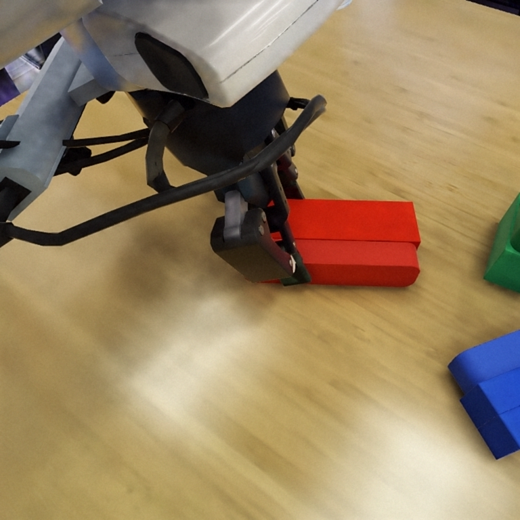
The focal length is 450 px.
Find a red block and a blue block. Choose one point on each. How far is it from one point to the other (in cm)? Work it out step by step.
Red block: pixel (349, 236), depth ≈ 32.1 cm
Blue block: pixel (475, 378), depth ≈ 26.7 cm
Difference across the image ≈ 10.7 cm
Depth difference = 32.1 - 26.7 = 5.4 cm
Total distance = √(difference across the image² + depth difference²) = √(10.7² + 5.4²) = 12.0 cm
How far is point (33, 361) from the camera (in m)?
0.303
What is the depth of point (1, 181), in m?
0.197
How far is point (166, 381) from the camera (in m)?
0.294
